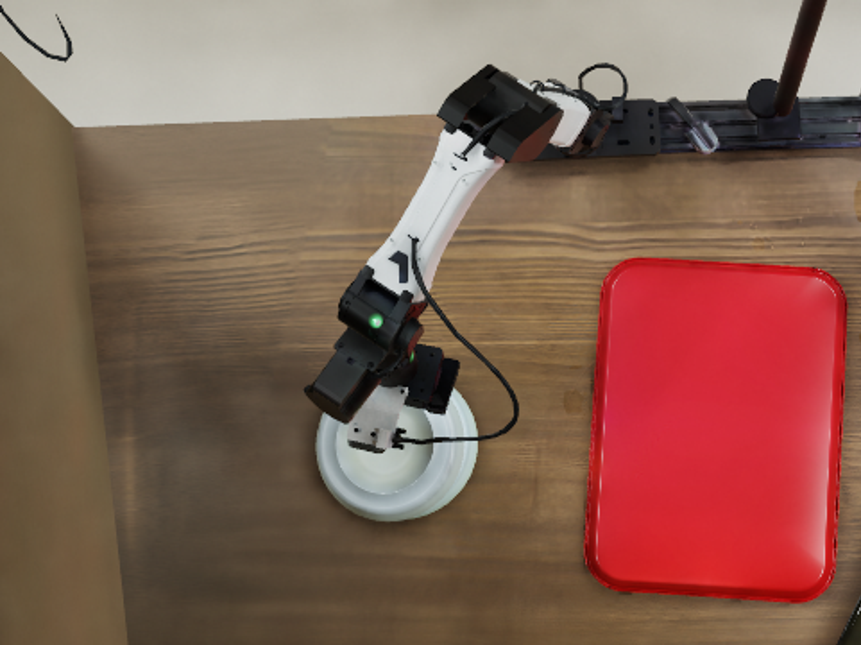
### Please check if the red tray located at <702, 477>'s width goes beyond 0.5m. (yes/no)
No.

### The red tray located at <702, 477> — depth?
2.44m.

